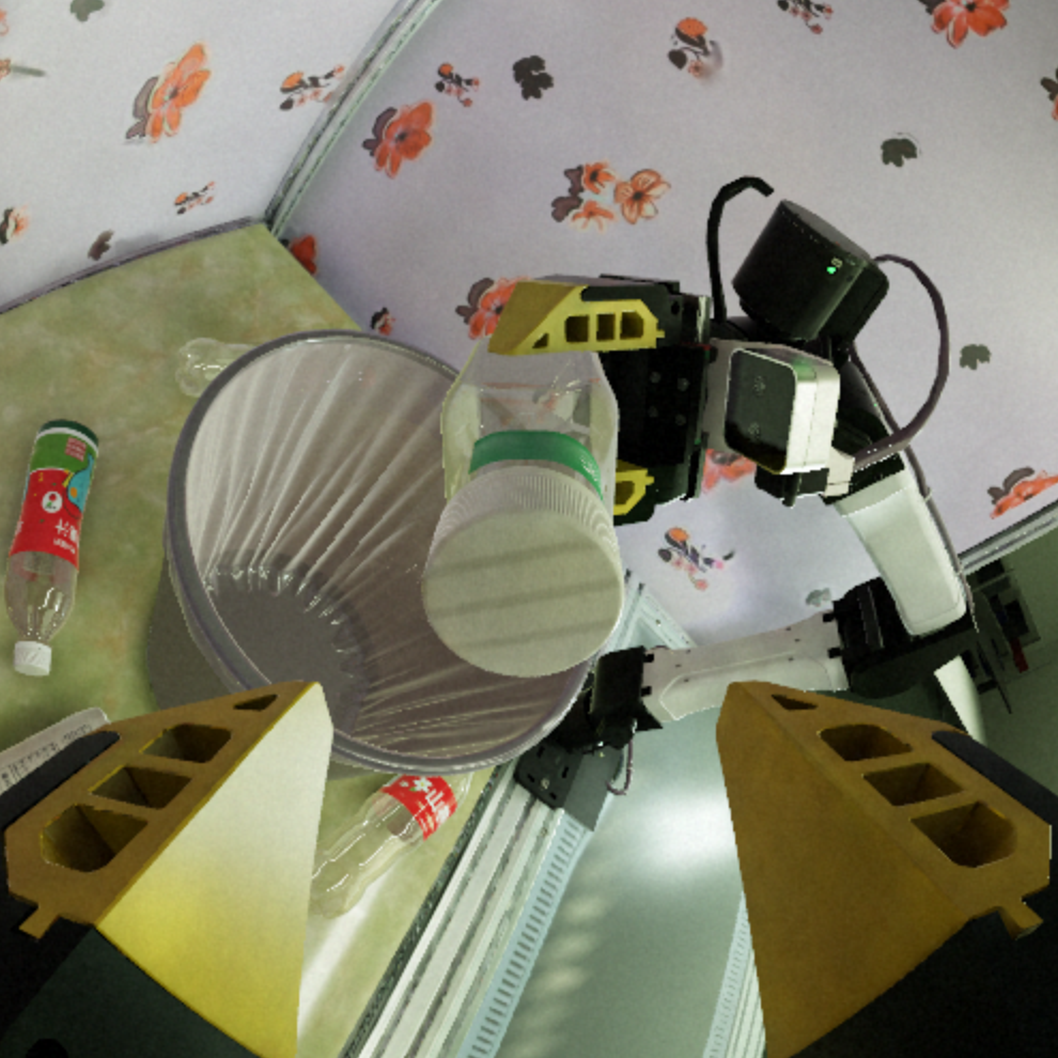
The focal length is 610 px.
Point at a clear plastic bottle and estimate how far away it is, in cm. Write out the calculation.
Position in the image: (524, 398)
Opposite edges: (440, 421), (617, 434)
Span in the image = sqrt((617 - 440)^2 + (434 - 421)^2) = 177 px
True span: about 4.9 cm
Depth = focal length * true span / span in the image = 610 * 4.9 / 177 = 16.9 cm
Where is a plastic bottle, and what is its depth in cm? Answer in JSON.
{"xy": [43, 565], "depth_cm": 33.2}
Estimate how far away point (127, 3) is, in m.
0.261
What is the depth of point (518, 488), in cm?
11.9
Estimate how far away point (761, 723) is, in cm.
8.3
